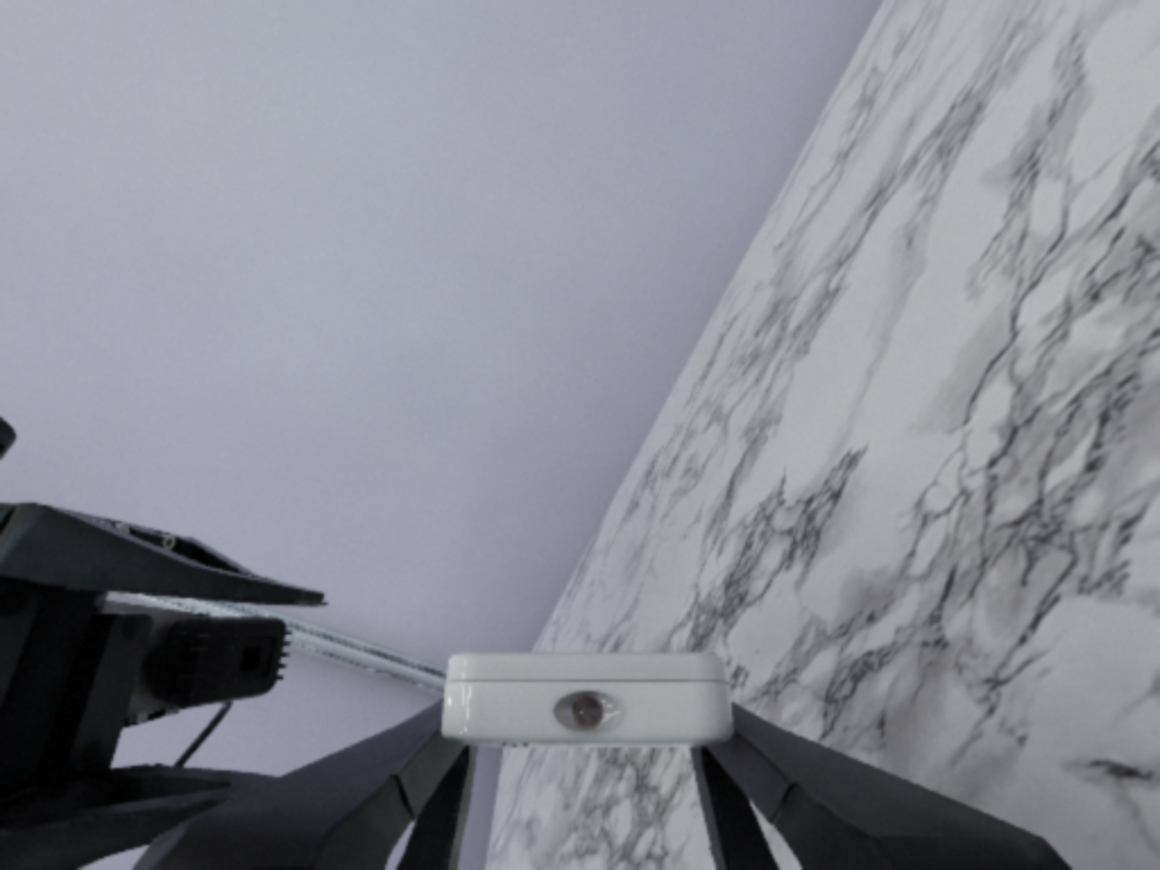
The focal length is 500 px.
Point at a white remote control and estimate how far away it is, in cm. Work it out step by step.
Pixel: (676, 714)
Endpoints: (444, 700), (728, 700)
Apparent size = 728 − 444 = 284 px
Real size ≈ 5.2 cm
Distance = focal length × real size / apparent size = 500 × 5.2 / 284 = 9.2 cm
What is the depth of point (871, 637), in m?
0.186
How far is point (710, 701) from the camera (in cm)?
9.0
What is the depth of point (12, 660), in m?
0.141
